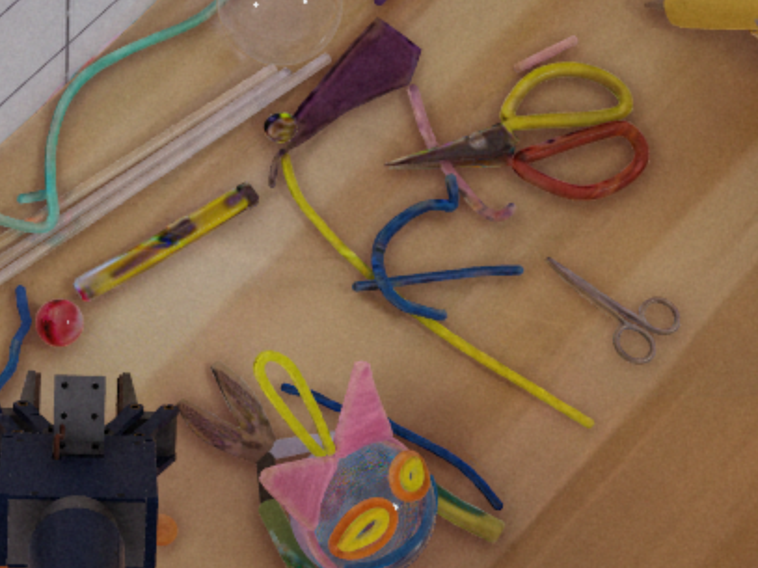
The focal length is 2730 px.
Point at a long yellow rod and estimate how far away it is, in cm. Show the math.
Location: (580, 416)
Edge pixels: (414, 314), (592, 426)
Size in pixels = √((592 - 414)² + (426 - 314)²) = 210 px
Real size ≈ 12.7 cm
Depth = focal length · real size / size in pixels = 2730 · 12.7 / 210 = 165.1 cm
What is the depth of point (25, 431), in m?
1.495
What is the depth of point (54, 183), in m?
1.692
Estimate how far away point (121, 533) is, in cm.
137.8
